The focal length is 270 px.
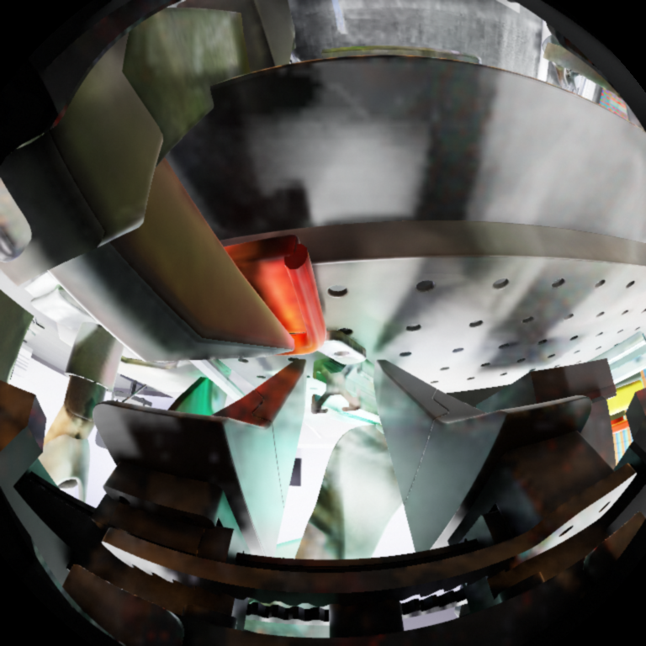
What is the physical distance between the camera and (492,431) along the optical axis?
3.7cm

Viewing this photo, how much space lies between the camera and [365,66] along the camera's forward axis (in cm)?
3.5

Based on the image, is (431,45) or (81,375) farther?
(431,45)

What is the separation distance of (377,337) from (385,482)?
6.1 centimetres

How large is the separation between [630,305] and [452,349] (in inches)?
4.21

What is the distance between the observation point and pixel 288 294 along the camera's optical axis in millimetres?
70

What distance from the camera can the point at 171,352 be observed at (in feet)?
0.115

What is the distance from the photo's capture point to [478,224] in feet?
0.216

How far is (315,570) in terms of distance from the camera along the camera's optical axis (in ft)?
0.109

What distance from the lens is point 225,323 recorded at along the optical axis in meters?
0.044

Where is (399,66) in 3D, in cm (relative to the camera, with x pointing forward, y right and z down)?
(3.4, 1.4, -4.8)

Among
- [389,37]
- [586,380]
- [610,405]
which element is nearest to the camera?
[586,380]

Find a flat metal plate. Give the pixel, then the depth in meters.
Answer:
(353,351), 0.102 meters

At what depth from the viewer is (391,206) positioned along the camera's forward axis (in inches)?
2.58

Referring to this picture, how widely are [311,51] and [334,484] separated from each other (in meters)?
0.915

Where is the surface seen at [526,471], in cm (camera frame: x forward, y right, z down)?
(3.2, 3.4, 2.5)

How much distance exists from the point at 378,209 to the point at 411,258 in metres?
0.016

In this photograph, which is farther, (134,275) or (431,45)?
(431,45)
